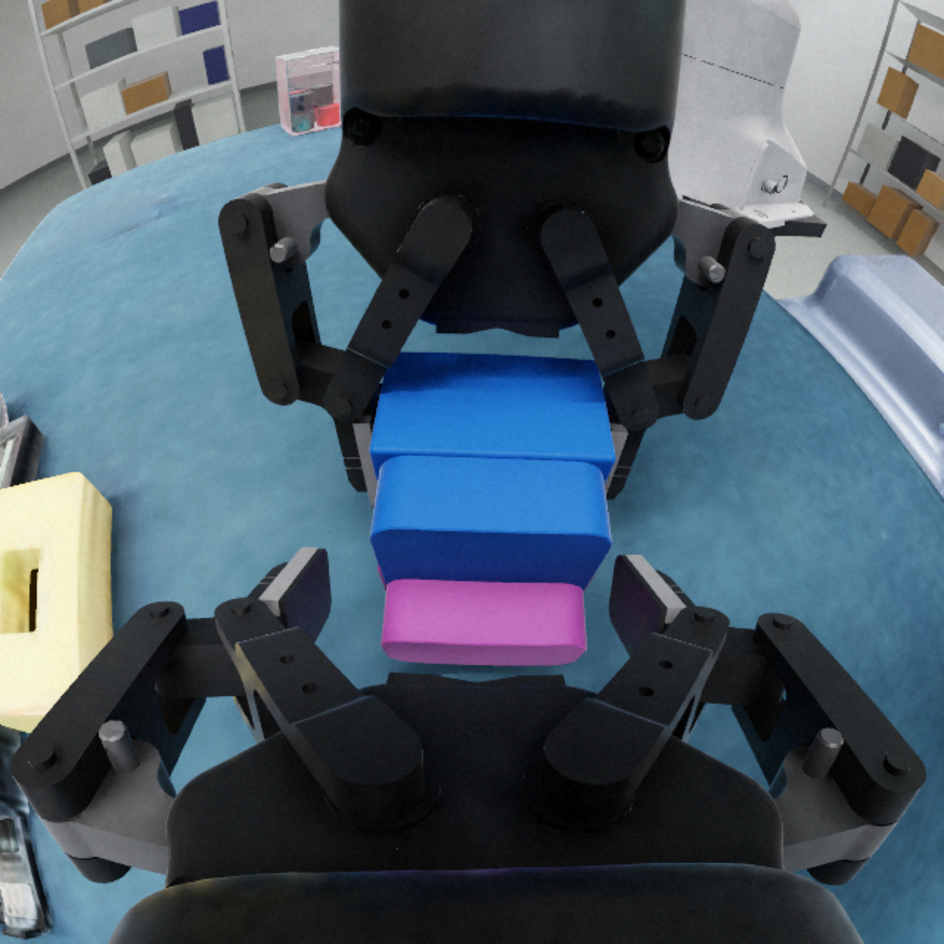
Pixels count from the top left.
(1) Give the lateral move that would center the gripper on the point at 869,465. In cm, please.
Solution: right: 24.3 cm
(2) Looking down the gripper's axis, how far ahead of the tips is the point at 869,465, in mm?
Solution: 85 mm
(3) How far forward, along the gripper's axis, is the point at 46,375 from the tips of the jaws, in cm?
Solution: 13.0 cm
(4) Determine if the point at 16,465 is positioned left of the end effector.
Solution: yes
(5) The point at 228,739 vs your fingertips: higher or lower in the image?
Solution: lower
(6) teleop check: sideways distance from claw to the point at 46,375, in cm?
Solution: left: 30.6 cm
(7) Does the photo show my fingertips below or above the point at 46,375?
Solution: below
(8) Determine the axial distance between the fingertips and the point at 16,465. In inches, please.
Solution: 1.9 in
